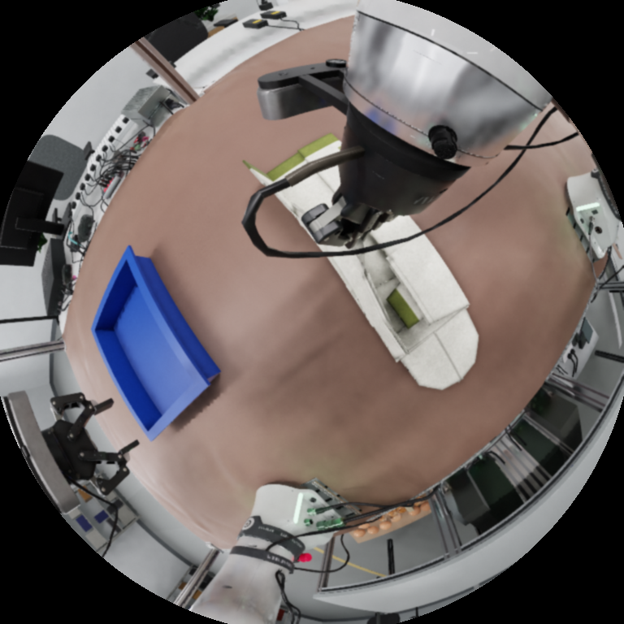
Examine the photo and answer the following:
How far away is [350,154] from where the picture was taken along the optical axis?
0.286ft

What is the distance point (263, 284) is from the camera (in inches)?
14.57

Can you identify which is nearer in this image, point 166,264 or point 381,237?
point 381,237

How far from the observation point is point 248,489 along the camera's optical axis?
407 mm

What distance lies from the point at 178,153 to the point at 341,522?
0.92 meters

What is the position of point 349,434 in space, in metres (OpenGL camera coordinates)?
(0.068, -0.221, -0.357)

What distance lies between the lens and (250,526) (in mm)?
261

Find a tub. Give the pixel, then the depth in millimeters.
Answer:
(140,300), 425 millimeters

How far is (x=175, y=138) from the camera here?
0.40 metres

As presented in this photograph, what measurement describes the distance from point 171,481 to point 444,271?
0.91m

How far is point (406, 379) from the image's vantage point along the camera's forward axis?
0.34 m

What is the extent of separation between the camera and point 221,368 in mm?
394

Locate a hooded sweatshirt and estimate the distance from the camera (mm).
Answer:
(440, 340), 317 mm

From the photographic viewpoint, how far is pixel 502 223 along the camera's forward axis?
0.29 m

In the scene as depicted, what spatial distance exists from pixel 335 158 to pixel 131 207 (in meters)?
0.67

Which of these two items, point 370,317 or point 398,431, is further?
point 398,431

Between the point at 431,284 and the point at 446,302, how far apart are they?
0.125 ft

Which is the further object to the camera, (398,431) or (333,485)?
(333,485)

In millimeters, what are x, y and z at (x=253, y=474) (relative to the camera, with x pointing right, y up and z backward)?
(-132, -370, -400)
